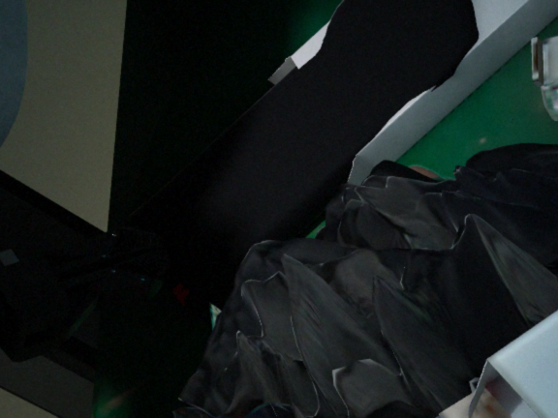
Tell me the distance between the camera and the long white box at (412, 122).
The distance between the lens and the long white box at (412, 122) is 2.37 m.
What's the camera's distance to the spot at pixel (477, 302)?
Seen from the camera, the spot at pixel (477, 302) lies at a depth of 2.10 m.
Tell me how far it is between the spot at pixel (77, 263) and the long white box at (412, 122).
distance from the spot at pixel (77, 263) to the long white box at (412, 122) is roughly 0.29 m
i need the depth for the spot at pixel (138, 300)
The spot at pixel (138, 300) appears at a camera distance of 2.42 m.
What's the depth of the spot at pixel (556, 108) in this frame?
The camera sees the spot at pixel (556, 108) at a depth of 2.30 m.
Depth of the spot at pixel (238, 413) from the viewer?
The camera sees the spot at pixel (238, 413) at a depth of 2.18 m.
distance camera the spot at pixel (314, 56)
From where the picture was taken, the spot at pixel (314, 56) is about 2.43 m away.
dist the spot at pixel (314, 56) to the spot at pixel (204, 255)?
The spot at pixel (314, 56) and the spot at pixel (204, 255) sit about 0.18 m from each other.
